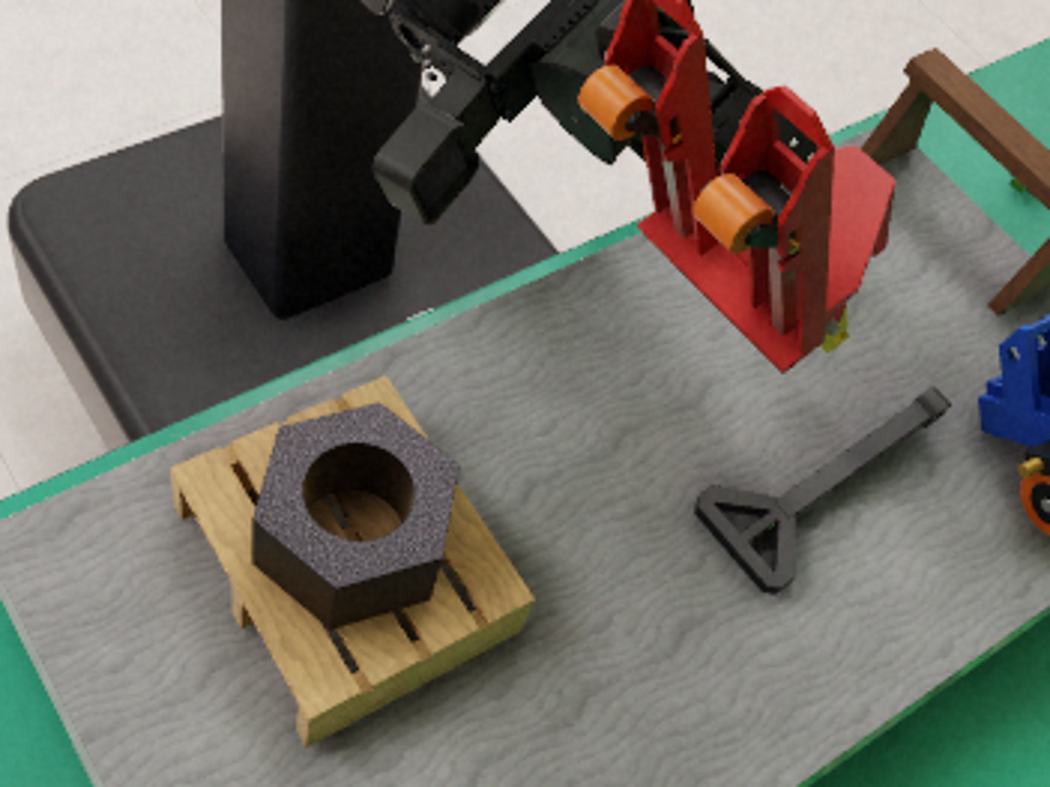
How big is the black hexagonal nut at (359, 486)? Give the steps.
Actual size ≈ 10.4 cm
Edge pixels: (325, 624), (380, 404)
Size in the image = √((380 − 325)² + (624 − 404)²) = 227 px
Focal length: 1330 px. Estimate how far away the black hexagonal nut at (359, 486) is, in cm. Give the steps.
Distance = focal length × actual size ÷ size in the image = 1330 × 10.4 ÷ 227 = 60.9 cm
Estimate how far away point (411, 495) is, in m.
0.61
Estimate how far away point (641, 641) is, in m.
0.66
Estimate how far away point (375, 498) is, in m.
0.64
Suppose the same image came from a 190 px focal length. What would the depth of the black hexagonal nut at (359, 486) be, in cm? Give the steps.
Distance = focal length × actual size ÷ size in the image = 190 × 10.4 ÷ 227 = 8.7 cm
